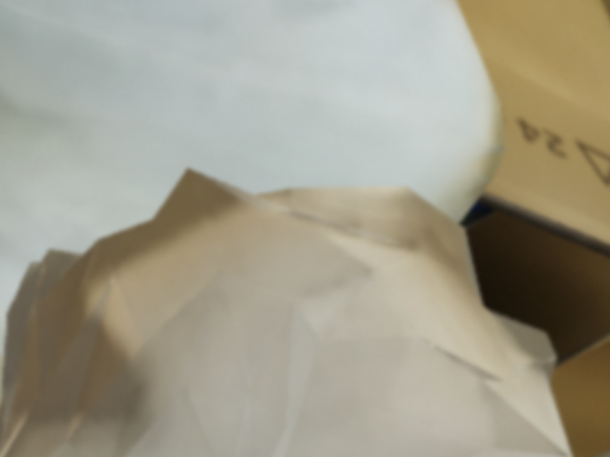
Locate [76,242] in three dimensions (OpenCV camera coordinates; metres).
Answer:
(-0.055, 0.003, 0.181)

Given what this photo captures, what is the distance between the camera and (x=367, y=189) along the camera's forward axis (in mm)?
75

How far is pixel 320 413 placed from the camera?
6.9 cm

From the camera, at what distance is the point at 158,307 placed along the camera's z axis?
0.08 m

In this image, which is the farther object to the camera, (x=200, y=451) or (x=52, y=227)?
(x=52, y=227)

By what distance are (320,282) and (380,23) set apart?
0.255 feet

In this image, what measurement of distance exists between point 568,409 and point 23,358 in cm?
28.7

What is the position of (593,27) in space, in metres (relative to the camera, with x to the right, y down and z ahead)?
(0.095, -0.066, 0.248)

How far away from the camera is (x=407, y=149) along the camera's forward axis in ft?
0.42

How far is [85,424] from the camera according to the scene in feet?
0.28

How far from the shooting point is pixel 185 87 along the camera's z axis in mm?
115

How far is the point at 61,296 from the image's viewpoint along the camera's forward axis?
0.283ft

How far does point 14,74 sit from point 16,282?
90mm

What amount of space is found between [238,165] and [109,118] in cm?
2.3

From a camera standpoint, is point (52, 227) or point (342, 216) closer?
point (342, 216)

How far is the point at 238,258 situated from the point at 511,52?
0.16 meters

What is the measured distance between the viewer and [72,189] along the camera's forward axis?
0.504 feet

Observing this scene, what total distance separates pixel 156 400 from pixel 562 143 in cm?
14.9

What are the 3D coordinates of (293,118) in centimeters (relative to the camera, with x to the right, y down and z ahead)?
(-0.2, -1.7, 11.9)

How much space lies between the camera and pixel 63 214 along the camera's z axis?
169 millimetres
